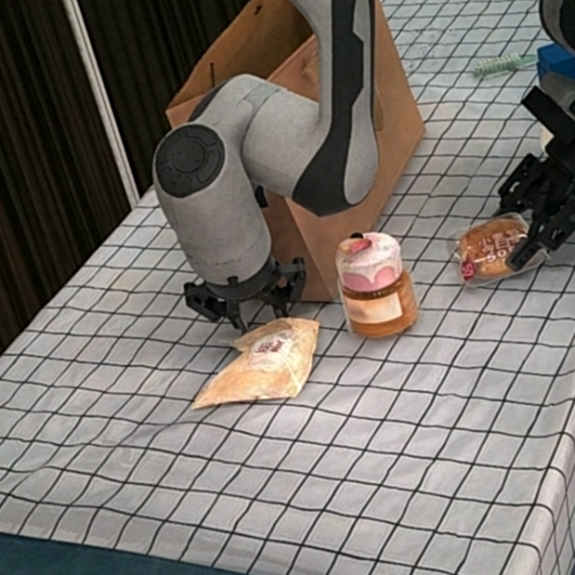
Operator: Does the camera see the light green brush at (x=490, y=69) from a shorter distance than the bread snack at (x=478, y=256)? Return a boolean.
Robot: False
Operator: What's the camera's distance to the pink dessert at (x=363, y=261)? Round it. Spell it out.
Robot: Five feet
Operator: Which one is deeper in the image, the point at (x=332, y=153) or the yellowish snack bag at (x=281, y=342)?
Robot: The yellowish snack bag at (x=281, y=342)
